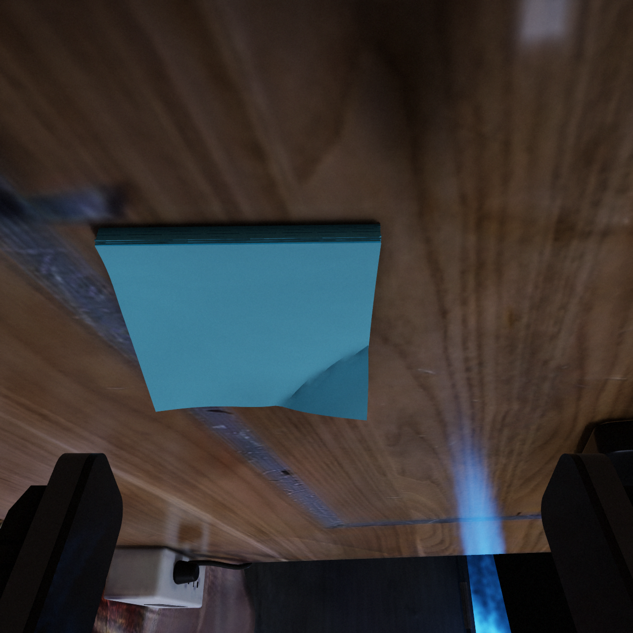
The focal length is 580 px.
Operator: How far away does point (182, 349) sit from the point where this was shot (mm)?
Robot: 189 mm
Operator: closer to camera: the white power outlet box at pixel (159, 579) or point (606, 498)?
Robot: point (606, 498)
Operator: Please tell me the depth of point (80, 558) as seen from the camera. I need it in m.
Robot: 0.097 m
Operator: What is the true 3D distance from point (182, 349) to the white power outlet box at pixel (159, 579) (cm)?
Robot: 50.4 cm
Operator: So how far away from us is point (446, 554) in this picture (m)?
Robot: 0.689 m
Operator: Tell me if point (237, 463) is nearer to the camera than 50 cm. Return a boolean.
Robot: true
